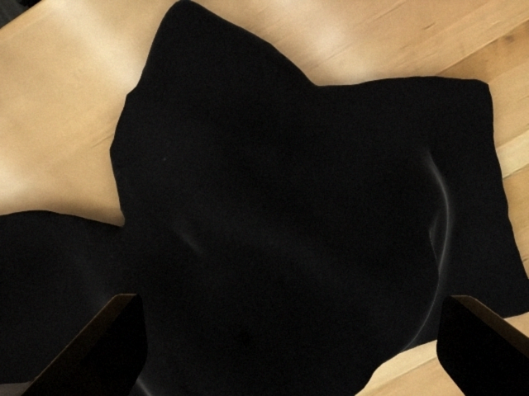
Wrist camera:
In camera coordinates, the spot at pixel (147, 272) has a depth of nineteen centimetres.
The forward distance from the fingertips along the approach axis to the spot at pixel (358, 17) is fourteen centimetres.
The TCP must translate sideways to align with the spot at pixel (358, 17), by six centimetres right.
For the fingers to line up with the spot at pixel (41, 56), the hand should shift seventeen centimetres left.
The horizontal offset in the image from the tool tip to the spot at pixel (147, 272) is nine centimetres left.
